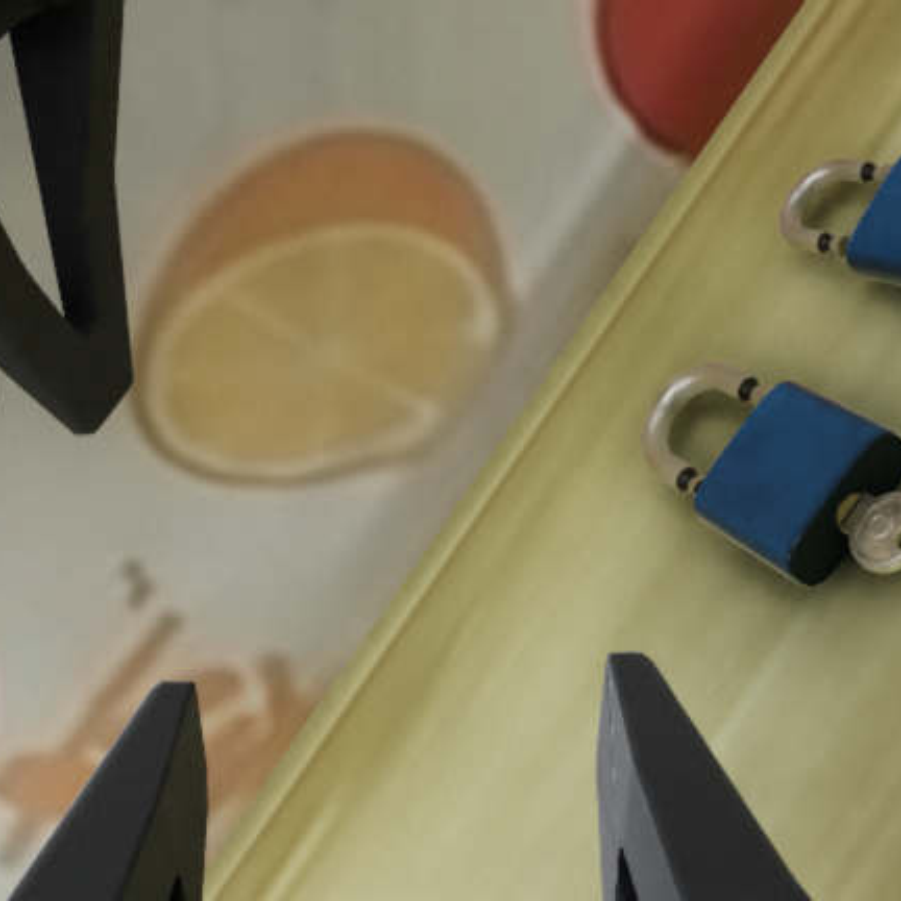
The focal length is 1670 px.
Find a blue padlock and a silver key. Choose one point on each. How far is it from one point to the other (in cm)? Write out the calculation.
Blue padlock: pixel (814, 486), depth ≈ 31.9 cm
Silver key: pixel (879, 543), depth ≈ 31.0 cm
Offset in the image plane ≈ 1.4 cm
Depth offset = 31.9 - 31.0 = 0.9 cm
Total distance = √(offset in the image plane² + depth offset²) = √(1.4² + 0.9²) = 1.7 cm
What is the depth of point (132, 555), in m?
0.371
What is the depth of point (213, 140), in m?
0.352
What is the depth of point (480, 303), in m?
0.403
